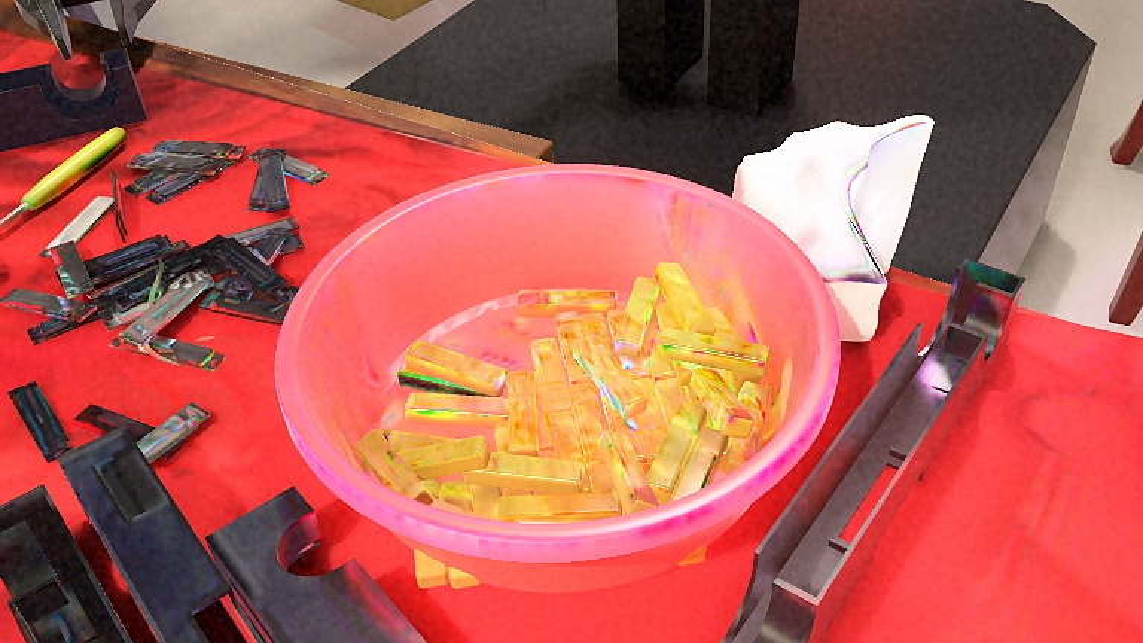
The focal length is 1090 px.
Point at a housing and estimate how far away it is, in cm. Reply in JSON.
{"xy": [139, 497], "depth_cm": 31.5}
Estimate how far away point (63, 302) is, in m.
0.423
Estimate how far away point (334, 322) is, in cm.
36.1
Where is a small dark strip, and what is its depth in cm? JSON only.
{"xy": [173, 250], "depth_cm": 44.5}
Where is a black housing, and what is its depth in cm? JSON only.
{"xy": [896, 432], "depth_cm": 35.7}
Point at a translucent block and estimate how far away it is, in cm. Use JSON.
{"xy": [575, 299], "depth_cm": 40.3}
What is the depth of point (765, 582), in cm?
30.9
